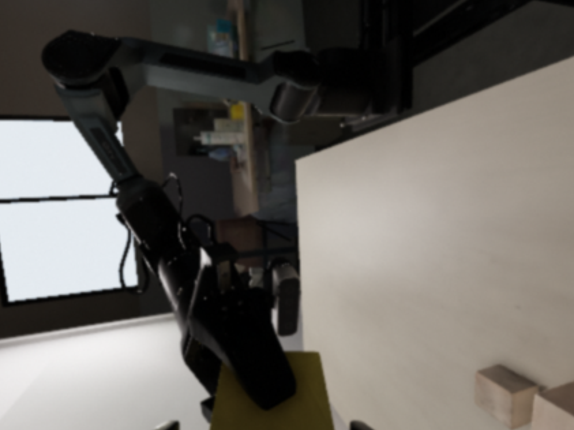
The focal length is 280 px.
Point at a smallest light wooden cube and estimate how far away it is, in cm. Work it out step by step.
Location: (513, 393)
Edge pixels: (492, 417), (516, 373)
Span in the image = sqrt((516 - 492)^2 + (417 - 373)^2) = 50 px
Real span ≈ 5.4 cm
Depth = focal length * real span / span in the image = 280 * 5.4 / 50 = 30.2 cm
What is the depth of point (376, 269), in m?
0.54
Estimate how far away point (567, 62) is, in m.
0.25
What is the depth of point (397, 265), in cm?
48.0
